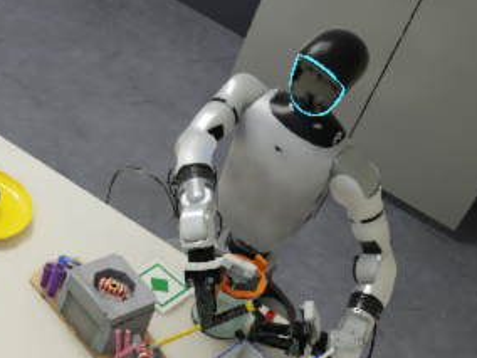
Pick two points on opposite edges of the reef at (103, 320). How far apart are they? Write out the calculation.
Physical size ≈ 15.8 cm
Edges: (80, 341), (147, 284)
Apparent size = √((147 - 80)² + (341 - 284)²) = 88 px
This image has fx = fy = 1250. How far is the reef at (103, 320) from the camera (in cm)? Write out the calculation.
Distance from the camera = focal length × physical size / apparent size = 1250 × 15.8 / 88 = 224.4 cm
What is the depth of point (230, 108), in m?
2.332
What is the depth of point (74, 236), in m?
2.430
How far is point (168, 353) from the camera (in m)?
2.296
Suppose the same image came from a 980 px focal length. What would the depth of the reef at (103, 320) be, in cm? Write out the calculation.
Distance from the camera = focal length × physical size / apparent size = 980 × 15.8 / 88 = 176.0 cm
